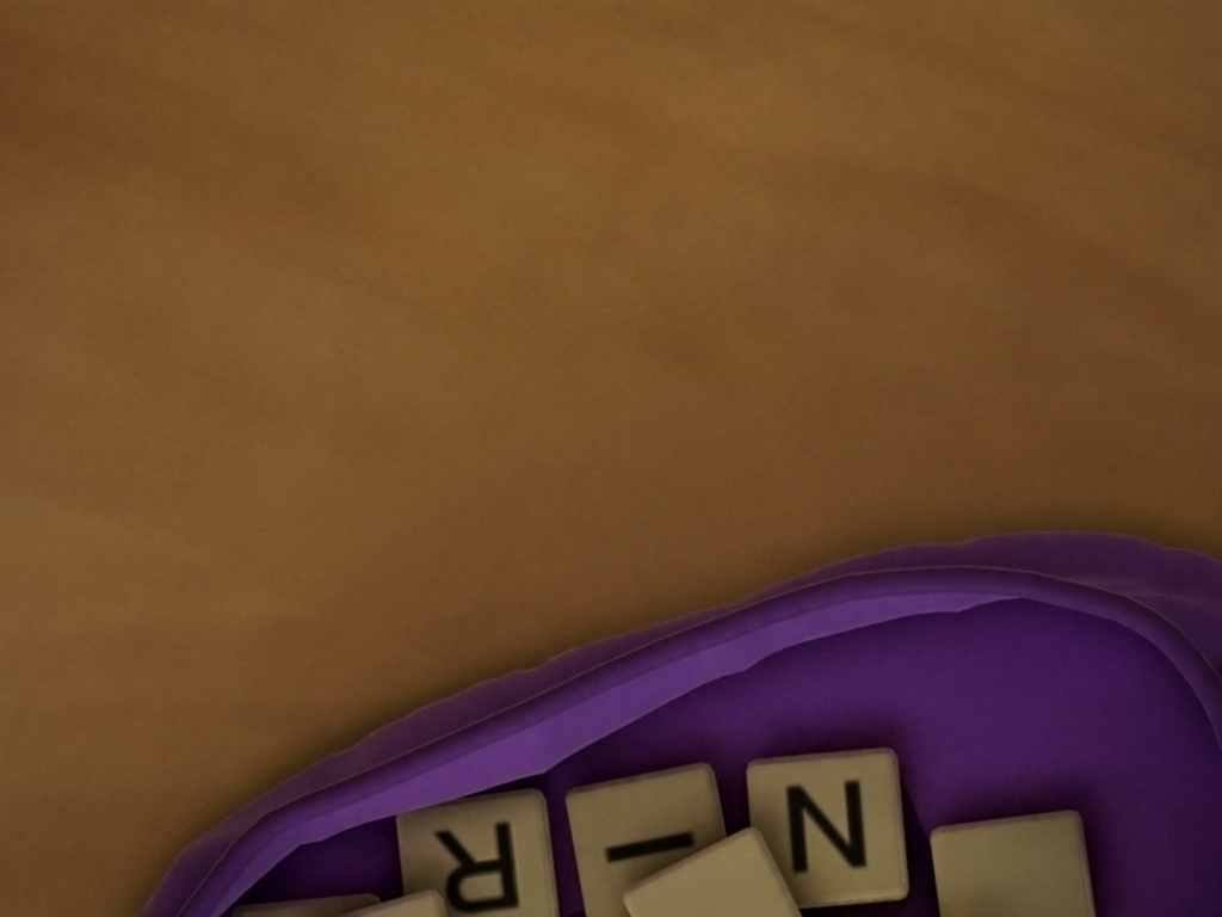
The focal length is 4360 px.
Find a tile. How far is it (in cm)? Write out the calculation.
Location: (791, 800)
Edge pixels: (820, 753), (834, 906)
Apparent span = √((834 − 820)² + (906 − 753)²) = 154 px
Actual span ≈ 1.9 cm
Distance = focal length × actual span / apparent span = 4360 × 1.9 / 154 = 53.8 cm
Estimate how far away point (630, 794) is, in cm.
54.2
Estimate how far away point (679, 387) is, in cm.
58.2
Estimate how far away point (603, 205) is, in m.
0.590
